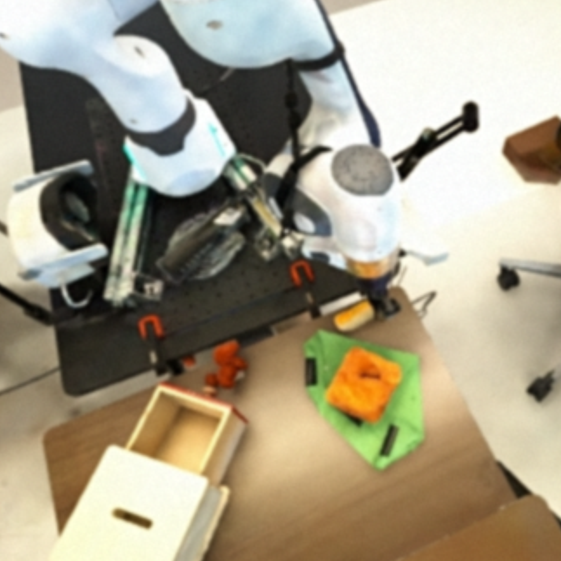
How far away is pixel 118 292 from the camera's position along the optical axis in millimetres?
925

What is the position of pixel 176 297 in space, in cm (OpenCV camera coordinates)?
(-17.0, 3.3, 94.6)

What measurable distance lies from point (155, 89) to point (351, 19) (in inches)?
74.25

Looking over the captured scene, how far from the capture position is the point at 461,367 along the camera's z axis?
150.6cm

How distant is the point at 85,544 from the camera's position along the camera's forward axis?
68.7 cm

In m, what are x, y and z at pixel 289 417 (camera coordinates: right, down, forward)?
(0.018, 0.219, 0.821)

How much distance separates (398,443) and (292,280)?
13.20 inches

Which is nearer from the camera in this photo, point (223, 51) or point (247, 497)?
point (223, 51)

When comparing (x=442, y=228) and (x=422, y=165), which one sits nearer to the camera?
(x=442, y=228)

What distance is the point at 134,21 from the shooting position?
1.35 metres

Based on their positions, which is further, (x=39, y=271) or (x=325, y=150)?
(x=39, y=271)

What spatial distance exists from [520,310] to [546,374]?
8.93 inches

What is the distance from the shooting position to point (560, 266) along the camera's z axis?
1.45 metres

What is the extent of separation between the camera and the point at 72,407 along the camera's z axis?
5.610ft

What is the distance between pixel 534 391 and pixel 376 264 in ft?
3.26

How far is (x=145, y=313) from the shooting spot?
94.3 centimetres

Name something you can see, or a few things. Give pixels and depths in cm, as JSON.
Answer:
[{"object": "orange plush toy", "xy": [362, 372], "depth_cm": 77.0}, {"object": "wooden box", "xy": [165, 490], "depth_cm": 69.8}]

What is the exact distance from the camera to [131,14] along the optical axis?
0.75 metres
